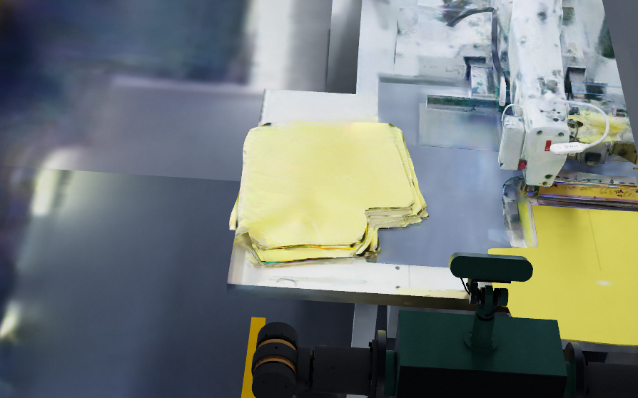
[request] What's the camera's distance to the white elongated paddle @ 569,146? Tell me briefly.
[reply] The white elongated paddle @ 569,146 sits 342cm from the camera.
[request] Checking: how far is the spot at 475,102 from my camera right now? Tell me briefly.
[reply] The spot at 475,102 has a depth from the camera of 392cm.
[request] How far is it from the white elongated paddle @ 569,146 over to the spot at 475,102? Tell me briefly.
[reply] Going straight from the white elongated paddle @ 569,146 to the spot at 475,102 covers 55cm.
